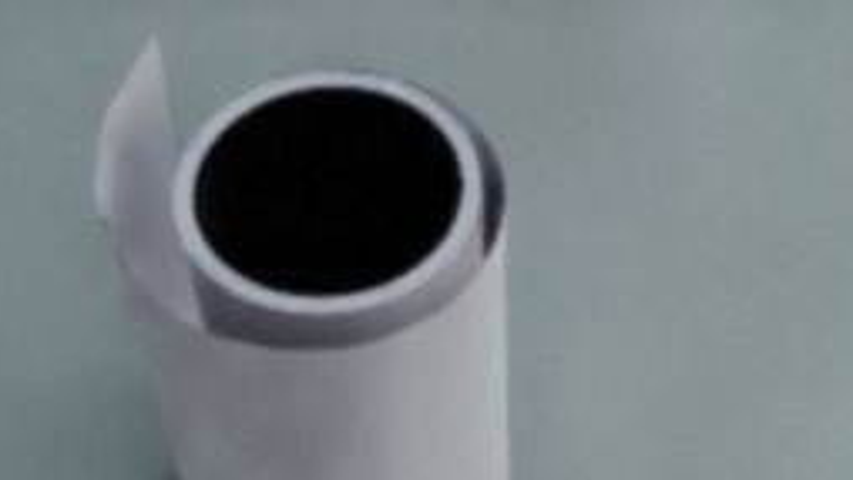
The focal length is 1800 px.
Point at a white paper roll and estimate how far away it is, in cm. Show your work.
Location: (246, 310)
Endpoints: (141, 343), (503, 335)
Apparent size = sqrt((503 - 141)^2 + (343 - 335)^2) = 362 px
Real size ≈ 3.3 cm
Distance = focal length * real size / apparent size = 1800 * 3.3 / 362 = 16.4 cm
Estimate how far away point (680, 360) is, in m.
0.219
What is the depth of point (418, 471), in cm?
17.2
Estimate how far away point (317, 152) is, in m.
0.174
